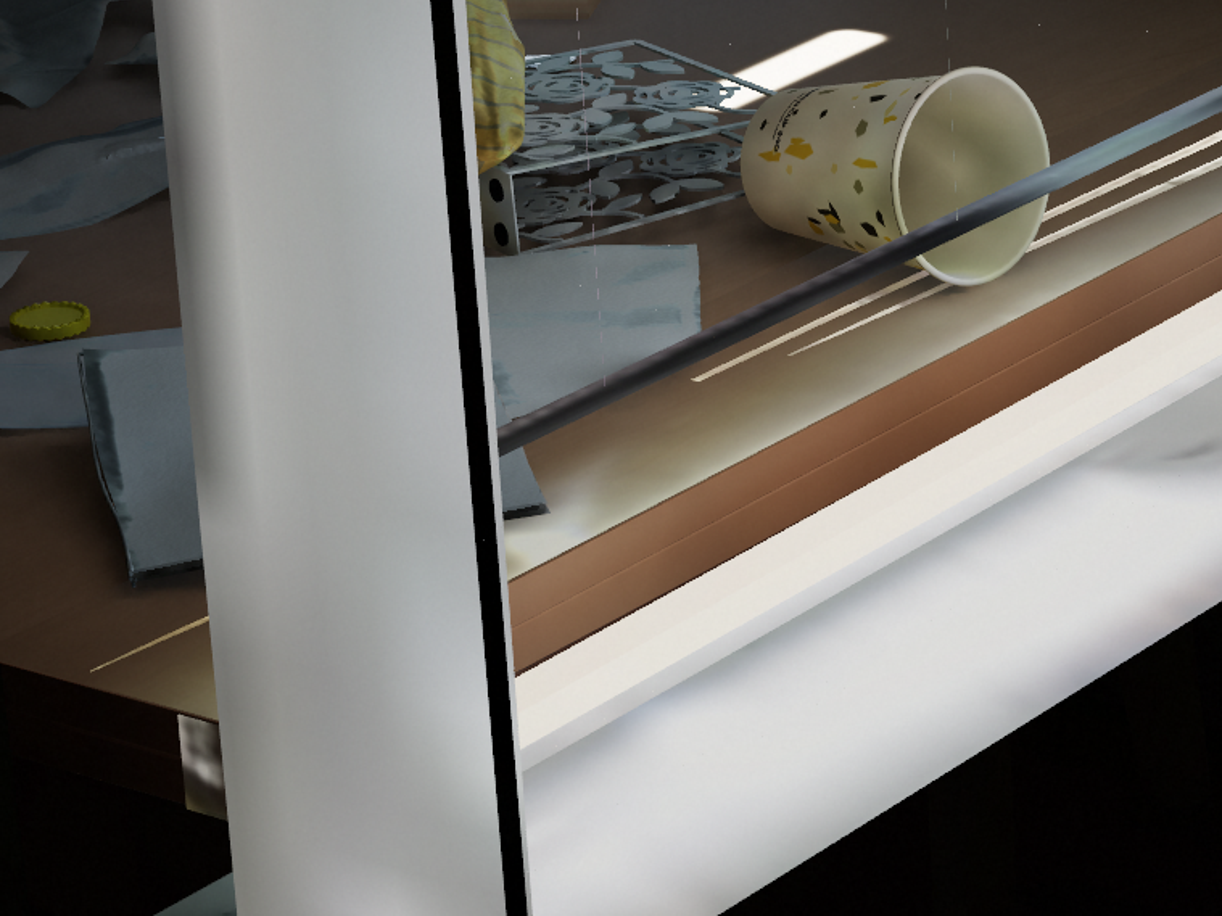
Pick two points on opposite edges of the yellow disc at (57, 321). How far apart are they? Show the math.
Real size ≈ 3.3 cm
Endpoints: (9, 321), (89, 321)
Size in the image = 89 − 9 = 80 px
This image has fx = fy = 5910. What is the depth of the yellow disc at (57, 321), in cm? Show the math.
Distance from the camera = focal length × real size / size in the image = 5910 × 3.3 / 80 = 243.8 cm
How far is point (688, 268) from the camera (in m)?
2.43
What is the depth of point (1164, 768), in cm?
368.2
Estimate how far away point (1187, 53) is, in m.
2.71
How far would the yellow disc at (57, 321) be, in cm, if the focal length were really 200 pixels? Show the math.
Distance from the camera = focal length × real size / size in the image = 200 × 3.3 / 80 = 8.2 cm
